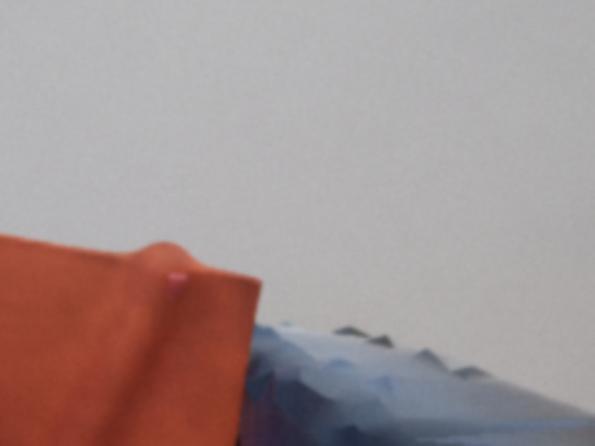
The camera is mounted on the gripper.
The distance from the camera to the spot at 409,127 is 0.690 metres.
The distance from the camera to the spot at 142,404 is 0.059 metres.
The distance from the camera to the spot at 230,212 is 0.653 metres.
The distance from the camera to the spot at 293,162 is 0.662 metres.
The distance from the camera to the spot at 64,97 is 0.589 metres.
